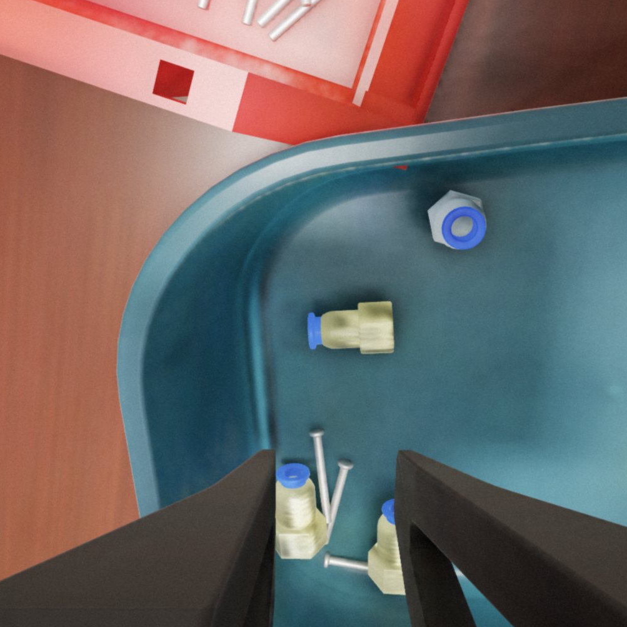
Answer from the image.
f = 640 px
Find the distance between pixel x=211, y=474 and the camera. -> roughly 16.8 cm
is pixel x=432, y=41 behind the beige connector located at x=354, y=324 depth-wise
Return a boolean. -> false
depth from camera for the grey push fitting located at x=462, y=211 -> roughly 15.7 cm
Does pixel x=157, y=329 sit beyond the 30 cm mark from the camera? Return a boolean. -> false
